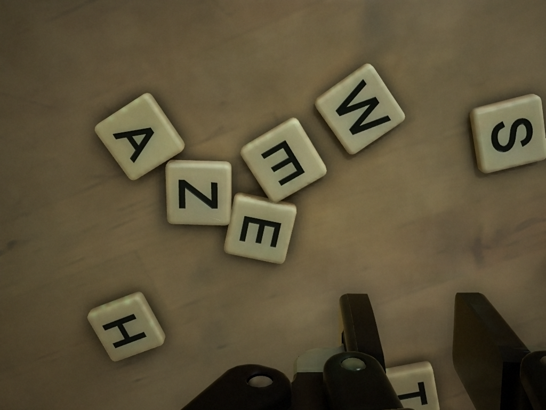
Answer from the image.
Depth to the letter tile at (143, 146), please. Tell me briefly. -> Somewhere near 176 mm.
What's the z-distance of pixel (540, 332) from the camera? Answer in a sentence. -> I'd estimate 200 mm.
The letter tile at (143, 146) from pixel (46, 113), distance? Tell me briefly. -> approx 30 mm
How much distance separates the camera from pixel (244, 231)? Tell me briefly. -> About 184 mm.
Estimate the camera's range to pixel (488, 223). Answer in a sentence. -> Pixel (488, 223) sits about 188 mm away.
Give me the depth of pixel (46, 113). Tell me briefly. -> Maybe 178 mm.
